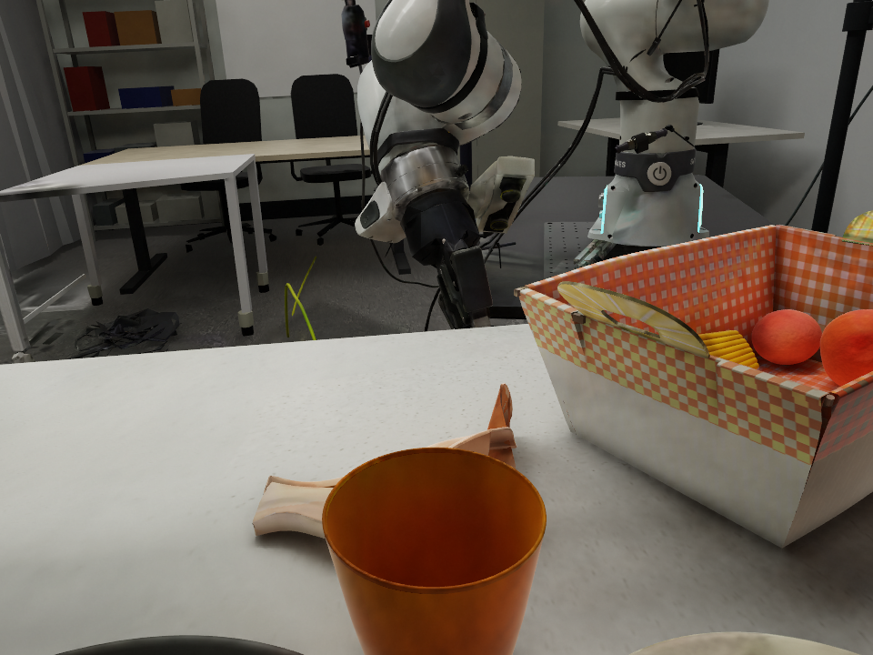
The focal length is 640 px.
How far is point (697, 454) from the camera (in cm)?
33.0
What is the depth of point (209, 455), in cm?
41.7
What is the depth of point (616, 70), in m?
0.587
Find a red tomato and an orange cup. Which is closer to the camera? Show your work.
Red tomato: at (787, 332), depth: about 46.8 cm
Orange cup: at (413, 540), depth: about 27.3 cm
Depths: 27.3 < 46.8
Closer: orange cup
